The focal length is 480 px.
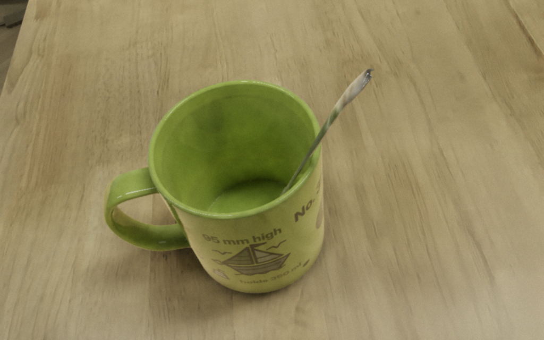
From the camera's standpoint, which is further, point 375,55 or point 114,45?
point 114,45

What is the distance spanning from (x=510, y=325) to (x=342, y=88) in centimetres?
20.0

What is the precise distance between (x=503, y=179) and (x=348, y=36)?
0.574ft

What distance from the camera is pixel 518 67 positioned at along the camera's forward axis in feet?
1.203

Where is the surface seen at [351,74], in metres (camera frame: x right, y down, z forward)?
(0.064, -0.076, 0.382)

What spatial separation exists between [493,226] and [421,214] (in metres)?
0.043

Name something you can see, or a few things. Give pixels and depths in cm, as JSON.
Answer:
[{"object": "spoon", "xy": [363, 81], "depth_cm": 16.3}, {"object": "green cup", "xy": [220, 189], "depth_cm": 32.1}]

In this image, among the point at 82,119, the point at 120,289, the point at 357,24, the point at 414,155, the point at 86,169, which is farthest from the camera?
the point at 357,24

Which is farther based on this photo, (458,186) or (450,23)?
(450,23)

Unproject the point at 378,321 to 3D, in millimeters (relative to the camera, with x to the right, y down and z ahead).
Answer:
(60, 85, 271)

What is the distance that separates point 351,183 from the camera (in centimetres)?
32.5

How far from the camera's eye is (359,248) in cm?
29.7

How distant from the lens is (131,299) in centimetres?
29.5

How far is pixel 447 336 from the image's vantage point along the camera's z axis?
26.3cm

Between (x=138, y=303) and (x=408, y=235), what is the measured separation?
0.562 ft

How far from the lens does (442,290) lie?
0.277m

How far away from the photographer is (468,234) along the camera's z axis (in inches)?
11.60

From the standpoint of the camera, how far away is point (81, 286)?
0.304m
